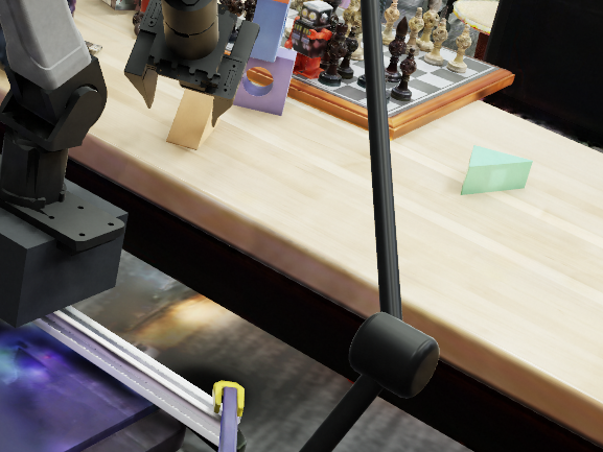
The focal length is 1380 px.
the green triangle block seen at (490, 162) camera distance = 160 cm
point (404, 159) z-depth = 165 cm
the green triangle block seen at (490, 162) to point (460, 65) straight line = 36 cm
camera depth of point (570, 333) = 134 cm
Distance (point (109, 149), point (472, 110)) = 57 cm
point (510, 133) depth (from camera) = 181 cm
